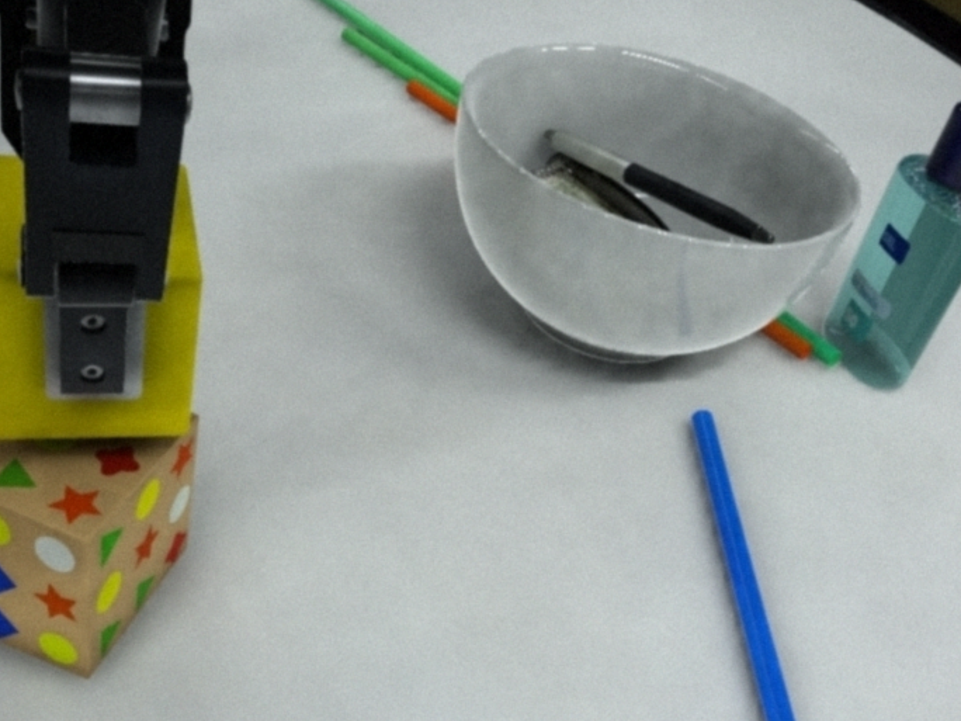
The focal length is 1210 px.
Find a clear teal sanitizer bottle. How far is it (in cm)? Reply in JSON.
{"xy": [915, 252], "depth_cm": 46.1}
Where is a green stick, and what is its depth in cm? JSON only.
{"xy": [410, 75], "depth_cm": 62.5}
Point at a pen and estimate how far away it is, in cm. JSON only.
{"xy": [700, 204], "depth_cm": 43.2}
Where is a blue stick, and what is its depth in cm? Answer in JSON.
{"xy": [741, 567], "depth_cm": 38.8}
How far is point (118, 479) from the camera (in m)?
0.301
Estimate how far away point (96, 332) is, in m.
0.262
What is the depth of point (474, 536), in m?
0.386
